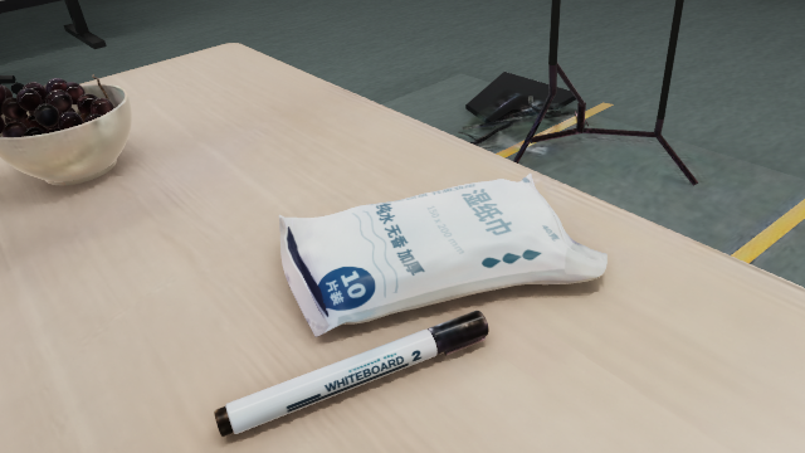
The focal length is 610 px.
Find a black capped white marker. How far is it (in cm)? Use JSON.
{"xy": [394, 361], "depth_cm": 31.0}
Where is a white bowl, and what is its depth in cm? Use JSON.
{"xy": [86, 141], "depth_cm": 49.5}
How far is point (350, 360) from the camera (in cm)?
30.8
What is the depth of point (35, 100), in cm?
51.5
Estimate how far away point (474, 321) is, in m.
0.33
